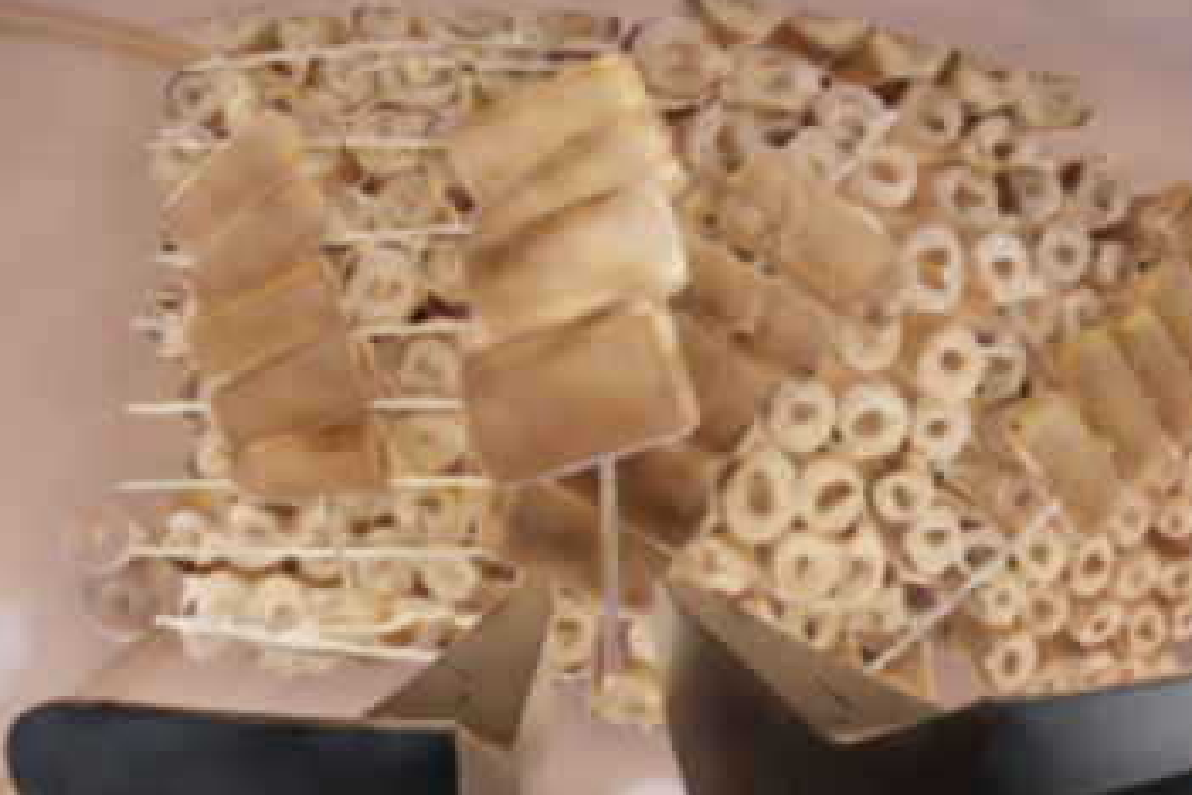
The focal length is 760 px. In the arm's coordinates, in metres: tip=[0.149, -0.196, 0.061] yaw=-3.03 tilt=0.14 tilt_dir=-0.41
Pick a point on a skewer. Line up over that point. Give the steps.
Skewer: pixel (579, 361)
Where the gripper would land: (604, 573)
Error right in the picture: about -0.005 m
Error up in the picture: about 0.035 m
Picture right, in the arm's axes = (cos(yaw), sin(yaw)) = (cos(-3.03), sin(-3.03)) = (-0.994, -0.111)
Picture up, in the arm's axes = (-sin(yaw), cos(yaw)) = (0.111, -0.994)
Move = error right * picture right + error up * picture up = -0.005 * (-0.994, -0.111) + 0.035 * (0.111, -0.994) = (0.009, -0.034) m
New position = tip + move = (0.149, -0.196) + (0.009, -0.034) = (0.158, -0.230) m
Distance to move = sqrt(0.009^2 + (-0.034)^2) = 0.035 m
Lined up before the move (within 0.02 m)? 0.035 >= 0.02, so no
